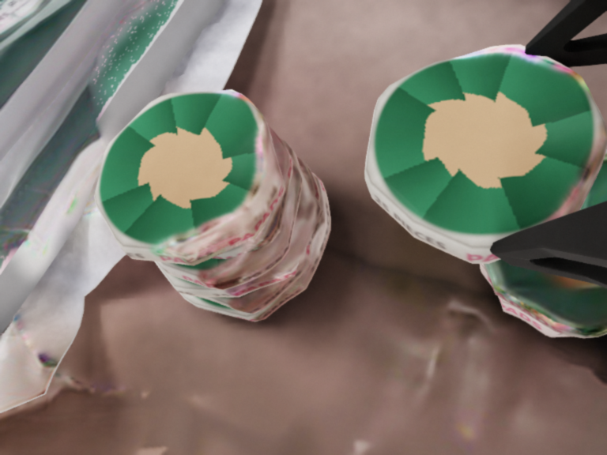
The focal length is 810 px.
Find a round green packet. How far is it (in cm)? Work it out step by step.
Pixel: (494, 177)
Endpoints: (379, 204), (592, 97)
Size in pixels = sqrt((592 - 379)^2 + (204 - 97)^2) = 238 px
Physical size ≈ 9.1 cm
Distance from the camera = focal length * physical size / size in pixels = 810 * 9.1 / 238 = 31.0 cm
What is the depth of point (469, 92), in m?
0.33
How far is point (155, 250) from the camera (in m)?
0.37
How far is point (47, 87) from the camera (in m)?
0.50
